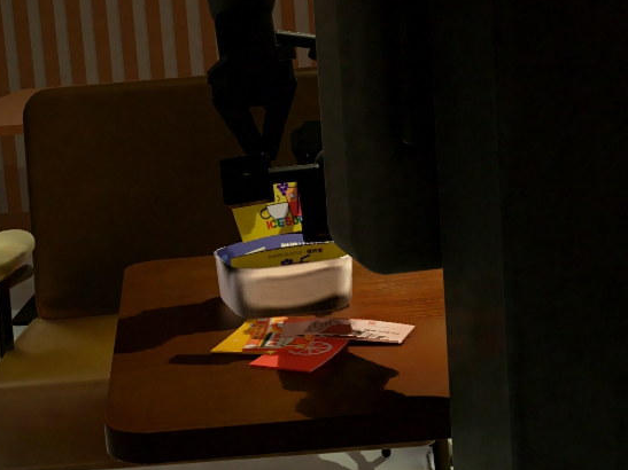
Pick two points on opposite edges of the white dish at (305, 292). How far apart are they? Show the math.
Physical size ~ 13.2 cm
Edge pixels: (219, 283), (352, 289)
Size in pixels = sqrt((352 - 219)**2 + (289 - 283)**2) = 133 px
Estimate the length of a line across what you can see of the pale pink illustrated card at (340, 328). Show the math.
Physical size ~ 11.5 cm
Edge pixels: (282, 326), (410, 332)
Size in pixels = sqrt((410 - 282)**2 + (332 - 326)**2) = 128 px
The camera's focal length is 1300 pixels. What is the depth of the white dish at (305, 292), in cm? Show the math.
Distance from the camera = focal length * physical size / size in pixels = 1300 * 13.2 / 133 = 129.0 cm
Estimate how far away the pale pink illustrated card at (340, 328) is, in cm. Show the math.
Distance from the camera = focal length * physical size / size in pixels = 1300 * 11.5 / 128 = 116.8 cm
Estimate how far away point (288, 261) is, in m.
1.261
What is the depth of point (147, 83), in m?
2.225
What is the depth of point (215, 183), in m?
2.206
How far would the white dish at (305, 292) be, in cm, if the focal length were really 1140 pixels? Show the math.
Distance from the camera = focal length * physical size / size in pixels = 1140 * 13.2 / 133 = 113.1 cm
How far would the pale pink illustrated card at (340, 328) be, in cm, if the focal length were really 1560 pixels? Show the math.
Distance from the camera = focal length * physical size / size in pixels = 1560 * 11.5 / 128 = 140.2 cm
